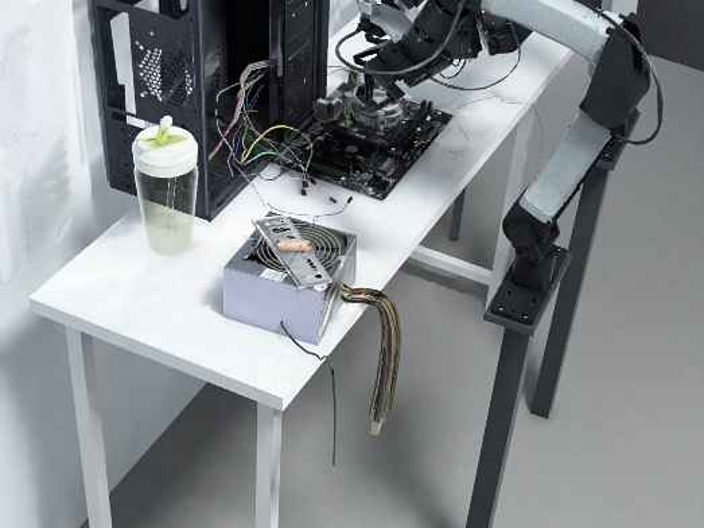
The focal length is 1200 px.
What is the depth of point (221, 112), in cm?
208.5
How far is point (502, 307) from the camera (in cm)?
178.6
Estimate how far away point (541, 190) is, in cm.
172.0
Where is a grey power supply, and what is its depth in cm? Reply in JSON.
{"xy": [272, 298], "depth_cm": 165.1}
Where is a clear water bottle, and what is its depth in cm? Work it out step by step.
Pixel: (162, 231)
Edge pixels: (141, 211), (194, 209)
Apparent span = sqrt((194 - 141)^2 + (211 - 209)^2) = 53 px
Actual span: about 7.4 cm
Distance = focal length * actual span / apparent span = 1200 * 7.4 / 53 = 167.5 cm
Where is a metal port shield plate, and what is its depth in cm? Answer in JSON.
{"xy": [307, 274], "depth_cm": 164.9}
